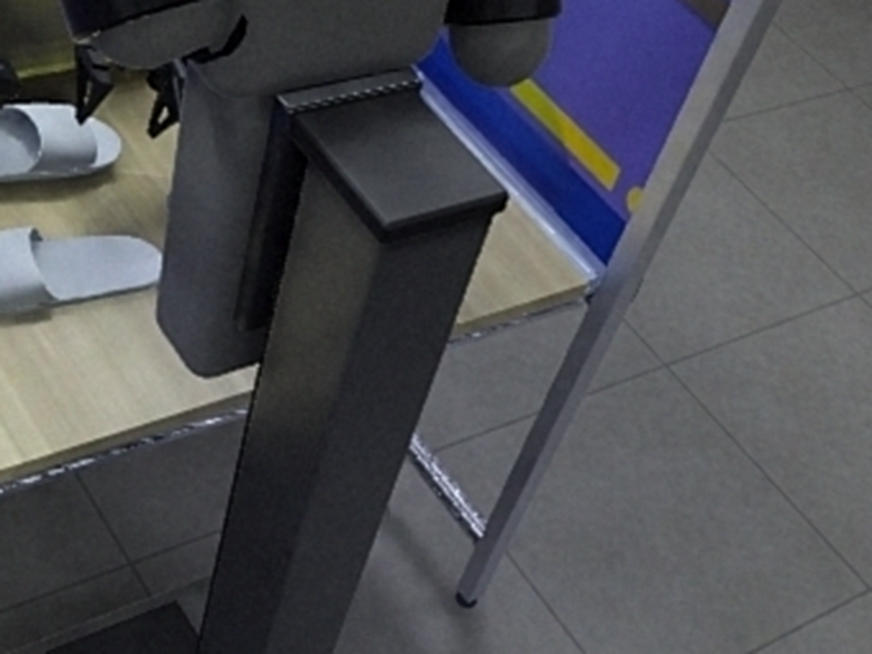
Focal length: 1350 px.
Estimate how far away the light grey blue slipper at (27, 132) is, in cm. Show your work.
Physical size ≈ 8.2 cm
Endpoints: (26, 105), (30, 178)
Size in pixels = √((30 − 26)² + (178 − 105)²) = 73 px
Distance = focal length × physical size ÷ size in pixels = 1350 × 8.2 ÷ 73 = 151.6 cm
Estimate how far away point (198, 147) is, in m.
1.00
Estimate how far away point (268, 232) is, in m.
1.02
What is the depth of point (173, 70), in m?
1.39
